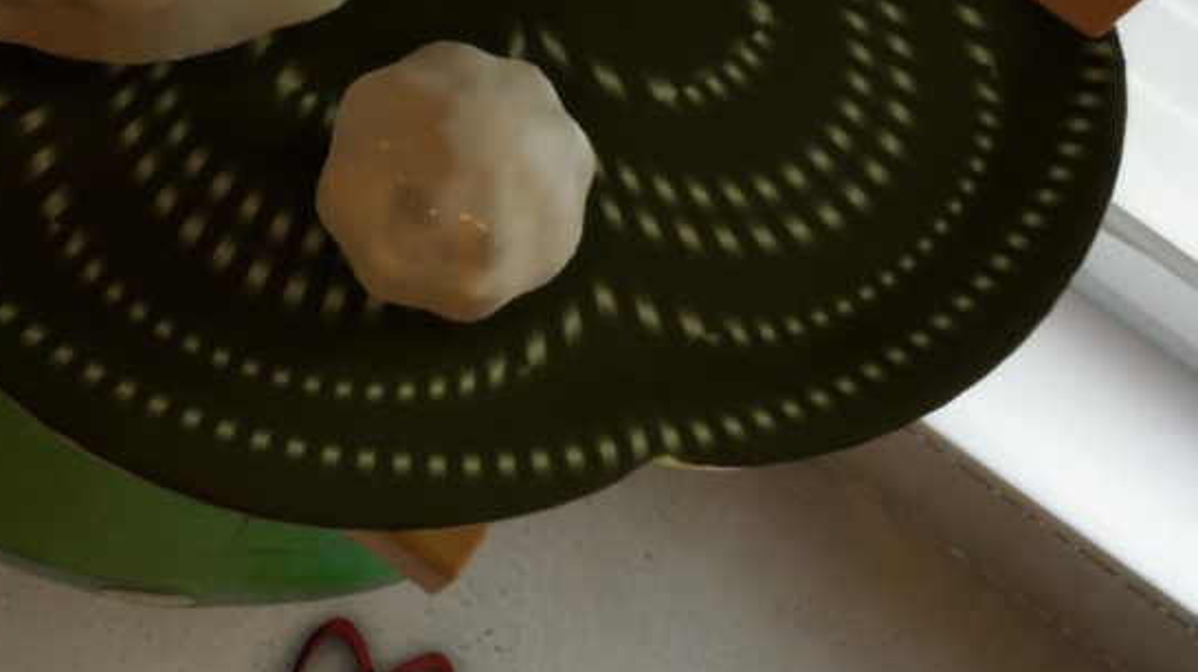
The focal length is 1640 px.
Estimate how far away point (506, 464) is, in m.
0.297
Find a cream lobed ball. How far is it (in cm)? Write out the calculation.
Position in the image: (451, 225)
Opposite edges: (422, 309), (492, 55)
Size in the image = √((492 − 422)² + (309 − 55)²) = 263 px
Real size ≈ 4.7 cm
Depth = focal length × real size / size in the image = 1640 × 4.7 / 263 = 29.3 cm
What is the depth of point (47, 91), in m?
0.309
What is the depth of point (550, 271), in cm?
29.2
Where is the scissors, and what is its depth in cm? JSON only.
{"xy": [350, 635], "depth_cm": 91.0}
